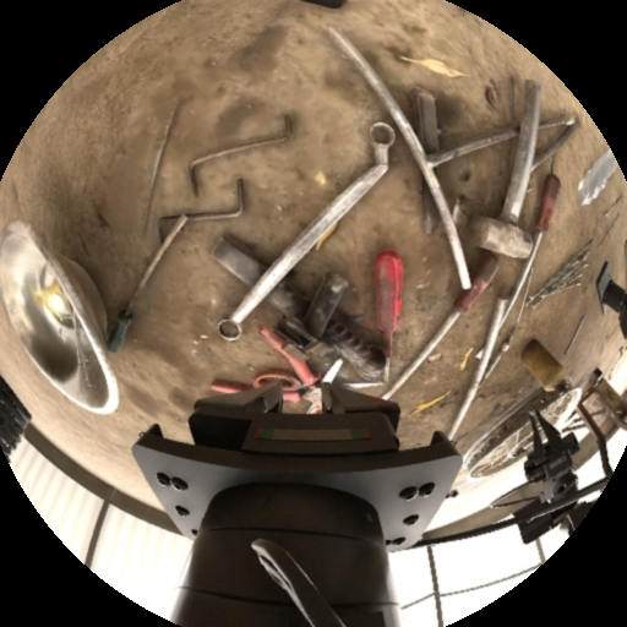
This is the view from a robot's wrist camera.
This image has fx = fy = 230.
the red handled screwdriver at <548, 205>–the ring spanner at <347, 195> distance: 282 millimeters.
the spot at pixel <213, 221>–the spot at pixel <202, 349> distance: 175 millimeters.
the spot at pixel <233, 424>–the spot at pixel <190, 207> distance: 225 millimeters.
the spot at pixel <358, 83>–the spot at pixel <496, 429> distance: 662 millimeters.
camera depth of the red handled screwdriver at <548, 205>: 173 millimeters.
